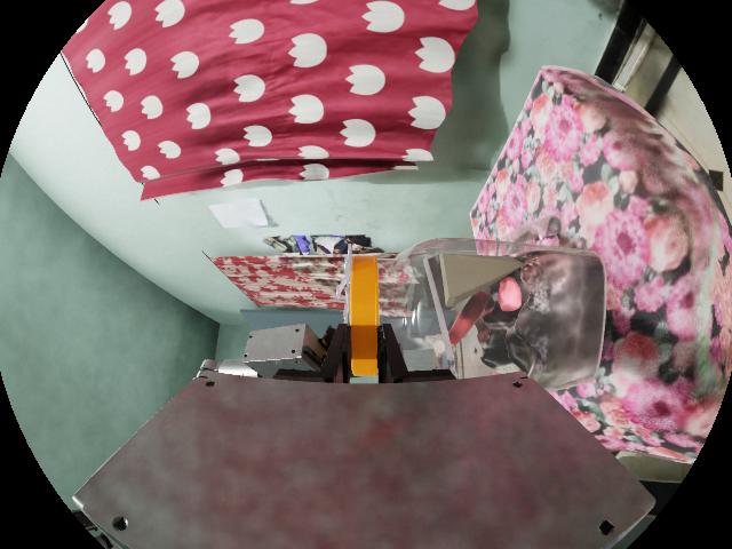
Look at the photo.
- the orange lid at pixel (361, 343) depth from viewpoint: 187 millimetres
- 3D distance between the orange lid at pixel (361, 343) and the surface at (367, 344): 4 millimetres
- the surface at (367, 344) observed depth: 188 millimetres
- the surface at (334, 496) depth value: 43 millimetres
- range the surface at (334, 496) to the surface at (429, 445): 30 millimetres
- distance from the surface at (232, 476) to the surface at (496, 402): 85 millimetres
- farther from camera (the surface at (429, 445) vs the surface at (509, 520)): The surface at (429, 445)
